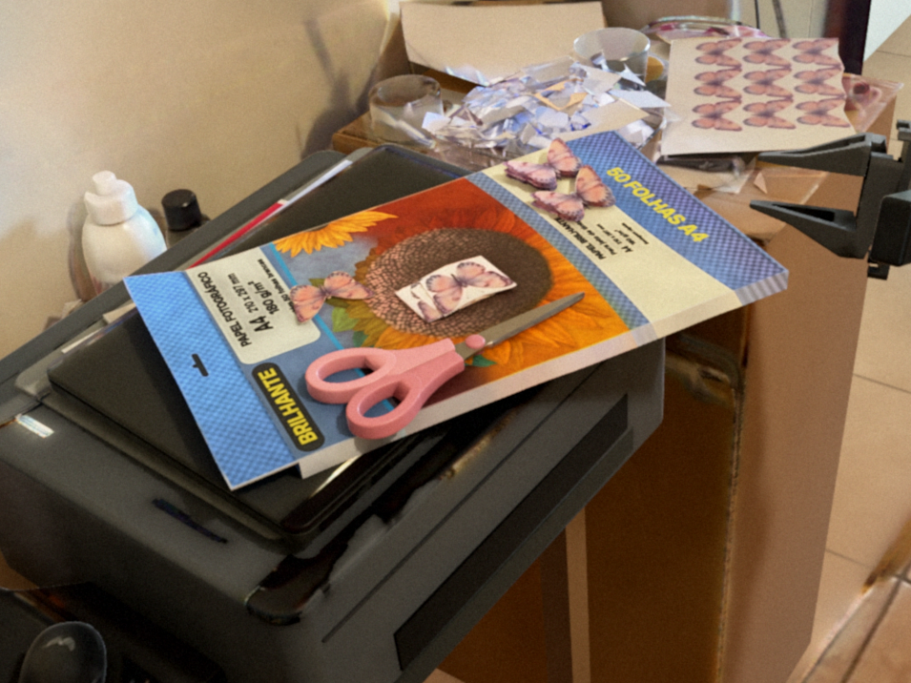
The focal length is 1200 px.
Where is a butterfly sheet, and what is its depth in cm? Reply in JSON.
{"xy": [788, 76], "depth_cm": 110.9}
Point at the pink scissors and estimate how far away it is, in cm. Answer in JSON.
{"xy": [438, 362], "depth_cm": 73.3}
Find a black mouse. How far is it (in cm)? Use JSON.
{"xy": [50, 678], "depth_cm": 72.0}
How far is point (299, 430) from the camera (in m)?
0.71
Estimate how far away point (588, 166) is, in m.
0.89
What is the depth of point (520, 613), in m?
1.52
